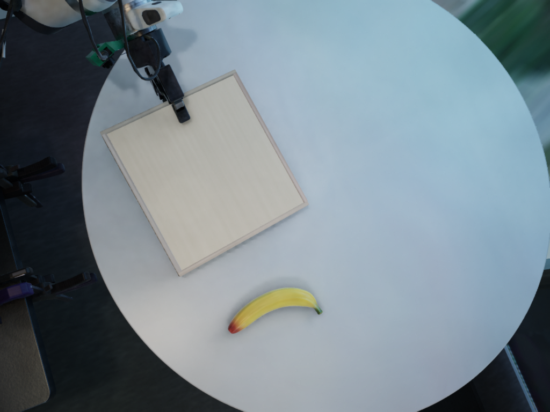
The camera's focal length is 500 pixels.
What depth would a depth sensor at the camera report for the spot at pixel [439, 398]?
Answer:
38.6 inches
What depth would a depth sensor at the camera report for the yellow banana at [267, 301]?
Answer:
36.9 inches
What depth would a depth sensor at the camera report for the spot at pixel [226, 352]?
Answer:
37.0 inches
What depth would a depth sensor at the camera report for the wooden tray at [199, 182]?
Answer:
36.7 inches
What depth would a depth sensor at the camera report for the spot at pixel [342, 245]?
Answer:
40.1 inches
What depth would a depth sensor at the camera report for the spot at pixel [392, 220]?
Answer:
41.3 inches
Along the viewing direction, how far away is the spot at pixel [391, 346]?
Answer:
38.9 inches
What is the distance between the camera and the spot at pixel [45, 304]?
Answer:
63.3 inches
